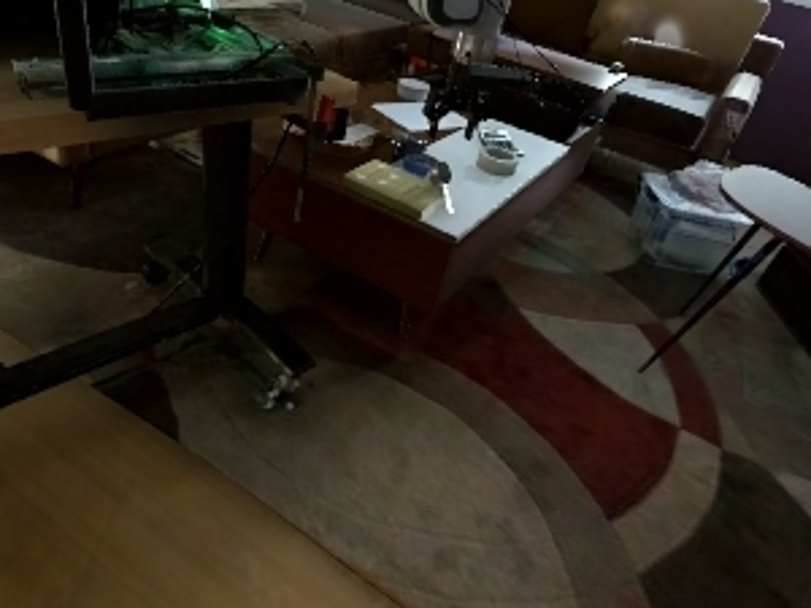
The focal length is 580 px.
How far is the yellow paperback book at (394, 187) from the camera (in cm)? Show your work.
Real size ~ 21.8 cm
Endpoints: (354, 169), (440, 208)
Size in the image = sqrt((440 - 354)**2 + (208 - 169)**2) = 94 px
Distance from the camera = focal length * real size / size in the image = 580 * 21.8 / 94 = 134.5 cm
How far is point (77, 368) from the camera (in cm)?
117.3
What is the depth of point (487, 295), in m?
1.85
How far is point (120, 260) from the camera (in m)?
1.66
